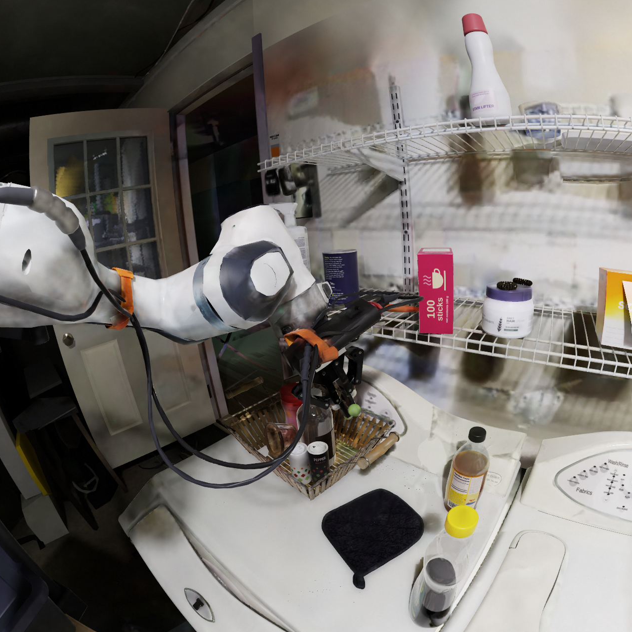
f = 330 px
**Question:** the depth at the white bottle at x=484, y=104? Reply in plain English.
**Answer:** The white bottle at x=484, y=104 appears at a camera distance of 42.1 centimeters.

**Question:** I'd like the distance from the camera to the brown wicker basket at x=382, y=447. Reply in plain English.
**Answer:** The brown wicker basket at x=382, y=447 lies at roughly 53.8 centimeters from the camera.

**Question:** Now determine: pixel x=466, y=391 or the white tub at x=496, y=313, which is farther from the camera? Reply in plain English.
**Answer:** In this photo, of pixel x=466, y=391 and the white tub at x=496, y=313, the more distant one is pixel x=466, y=391.

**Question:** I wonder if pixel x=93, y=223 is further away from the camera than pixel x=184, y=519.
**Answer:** yes

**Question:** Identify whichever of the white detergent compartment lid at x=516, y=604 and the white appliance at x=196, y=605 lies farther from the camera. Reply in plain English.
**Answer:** Between the white detergent compartment lid at x=516, y=604 and the white appliance at x=196, y=605, the object deeper in the scene is the white appliance.

